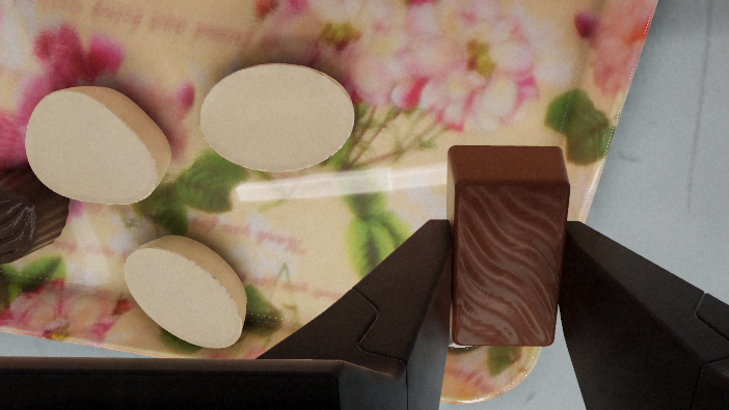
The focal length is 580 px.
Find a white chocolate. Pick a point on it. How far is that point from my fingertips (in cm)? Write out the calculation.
Where the fingertips would meet: pixel (492, 246), depth ≈ 10.9 cm
White chocolate: pixel (167, 276), depth ≈ 17.0 cm
Ahead = object depth - fingertip depth = 17.0 - 10.9 = 6.1 cm
Right of the fingertips ≈ -9.1 cm
Down from the fingertips ≈ 1.5 cm
Straight-line distance = sqrt(ahead^2 + right^2 + down^2) = sqrt(6.1^2 + (-9.1)^2 + 1.5^2) = 11.1 cm
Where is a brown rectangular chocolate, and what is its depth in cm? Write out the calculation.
Position in the image: (492, 268)
Opposite edges: (508, 145), (508, 346)
Span in pixels = 346 - 145 = 201 px
Actual span ≈ 3.7 cm
Distance from the camera = focal length * actual span / span in pixels = 580 * 3.7 / 201 = 10.7 cm
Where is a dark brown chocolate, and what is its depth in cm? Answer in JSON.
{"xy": [24, 224], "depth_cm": 16.2}
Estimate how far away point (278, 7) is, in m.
0.150
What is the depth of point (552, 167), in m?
0.097
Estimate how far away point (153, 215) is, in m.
0.176
